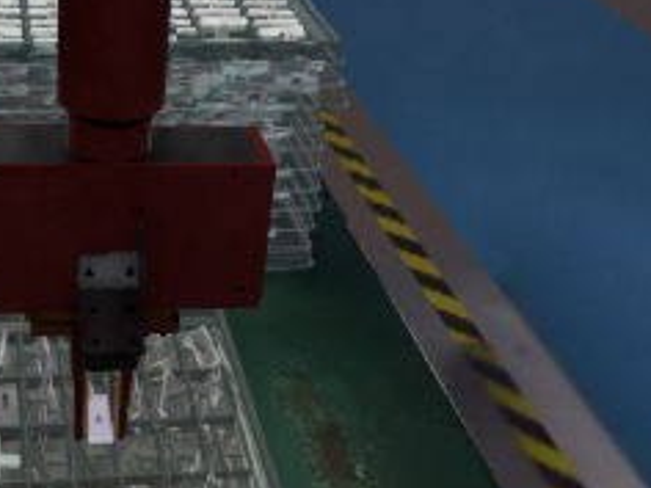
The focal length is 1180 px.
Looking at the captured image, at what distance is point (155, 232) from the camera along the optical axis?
1.680 feet

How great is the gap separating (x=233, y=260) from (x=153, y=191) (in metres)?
0.052

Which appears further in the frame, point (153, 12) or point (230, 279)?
point (230, 279)

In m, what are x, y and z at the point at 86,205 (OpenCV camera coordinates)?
(-0.102, -0.017, 0.497)

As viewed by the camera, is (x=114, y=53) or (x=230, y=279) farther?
(x=230, y=279)

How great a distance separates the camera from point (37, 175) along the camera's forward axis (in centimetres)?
48.4

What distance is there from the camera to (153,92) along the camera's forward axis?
1.589 feet

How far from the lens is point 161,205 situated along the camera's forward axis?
506mm

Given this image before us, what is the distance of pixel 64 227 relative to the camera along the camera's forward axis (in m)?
0.500

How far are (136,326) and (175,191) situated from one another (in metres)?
0.061

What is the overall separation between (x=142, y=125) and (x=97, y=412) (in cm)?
16.7

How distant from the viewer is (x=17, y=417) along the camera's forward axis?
23.96 inches

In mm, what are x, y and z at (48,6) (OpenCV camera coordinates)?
(-215, -185, 900)

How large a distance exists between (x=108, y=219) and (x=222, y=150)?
5.8 centimetres

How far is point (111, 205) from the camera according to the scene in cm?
50.0

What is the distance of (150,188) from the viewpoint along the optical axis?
50.1 cm

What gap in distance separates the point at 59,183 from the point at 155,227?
0.156 ft

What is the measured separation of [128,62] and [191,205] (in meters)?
0.073

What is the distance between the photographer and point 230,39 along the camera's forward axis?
88.2 cm

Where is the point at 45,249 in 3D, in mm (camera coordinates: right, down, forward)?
(-122, 2, 502)

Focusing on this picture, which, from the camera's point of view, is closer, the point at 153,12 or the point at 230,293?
the point at 153,12
